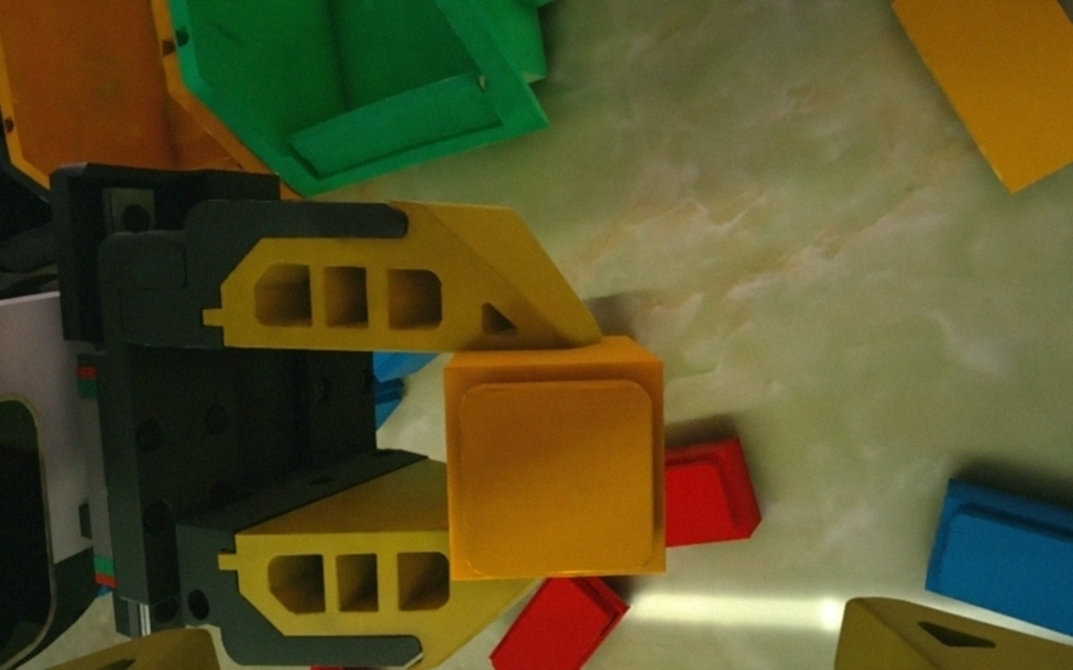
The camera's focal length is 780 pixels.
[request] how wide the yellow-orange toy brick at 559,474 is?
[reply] Around 3.1 cm
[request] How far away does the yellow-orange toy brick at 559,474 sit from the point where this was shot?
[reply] Around 10.8 cm
